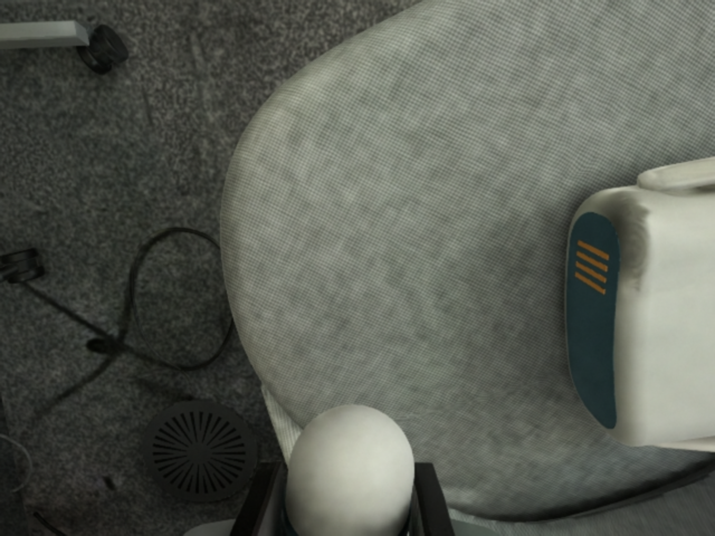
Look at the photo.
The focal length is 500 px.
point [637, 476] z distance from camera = 0.424 meters.
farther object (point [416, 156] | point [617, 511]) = Point [617, 511].
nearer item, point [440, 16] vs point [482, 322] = Point [440, 16].
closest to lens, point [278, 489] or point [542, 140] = Point [278, 489].
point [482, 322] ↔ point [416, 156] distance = 0.130 meters.
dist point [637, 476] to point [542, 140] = 0.302 meters.
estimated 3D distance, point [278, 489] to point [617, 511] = 0.385 meters.
